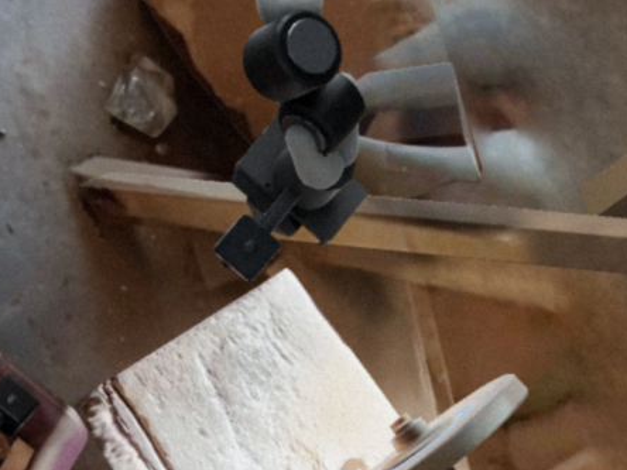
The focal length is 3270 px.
What distance separates the tall wooden stand seen at (x=462, y=232) from the camera? Round it.
Answer: 318 cm
Who's closer to the camera, the round grinding wheel seen at (x=444, y=436) or the spot at (x=602, y=199)?
Answer: The round grinding wheel seen at (x=444, y=436)
Does the spot at (x=333, y=376) or the small translucent chunk seen at (x=140, y=109) sit farther from the camera?
Answer: The small translucent chunk seen at (x=140, y=109)
How far away from the viewer does the spot at (x=325, y=465) sit? Round it.
Answer: 281 cm
How far is the spot at (x=201, y=466) from where the picture was taken? Round it.
Answer: 274 cm
camera to the spot at (x=588, y=235) longer than camera to the spot at (x=312, y=93)? Write 1 for yes and 0 for no.
Answer: 1
Estimate the distance between the camera and the spot at (x=348, y=459). Round it.
Answer: 281 cm
